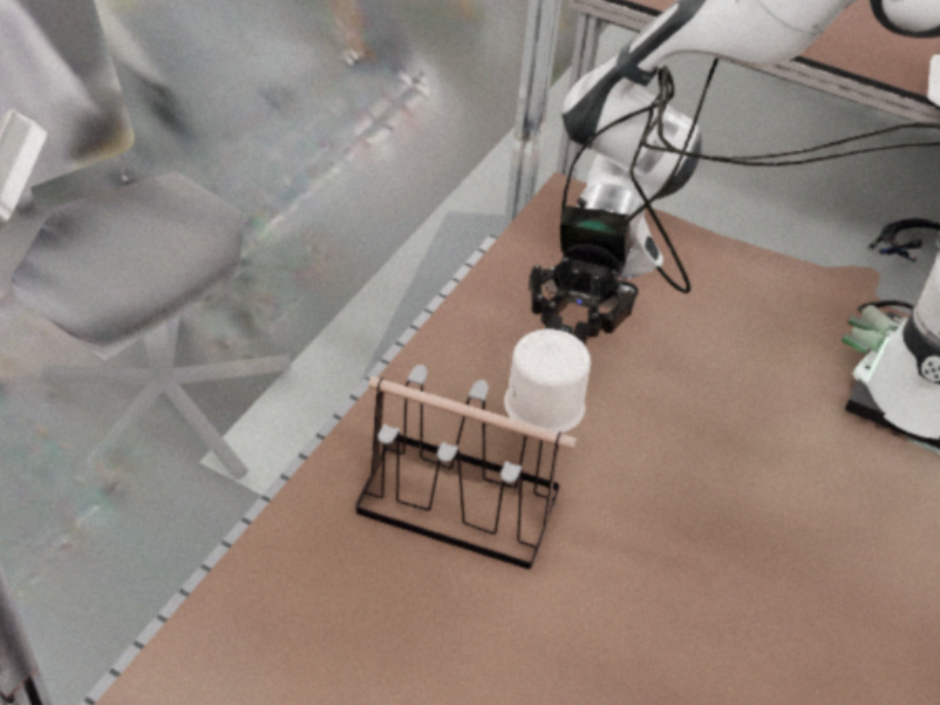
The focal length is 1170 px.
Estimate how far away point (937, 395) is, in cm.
149.8
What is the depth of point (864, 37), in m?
2.293
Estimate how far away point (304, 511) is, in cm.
145.0
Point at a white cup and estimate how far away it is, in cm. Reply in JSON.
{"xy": [539, 372], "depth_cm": 130.4}
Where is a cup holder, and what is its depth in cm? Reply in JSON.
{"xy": [523, 428], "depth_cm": 132.1}
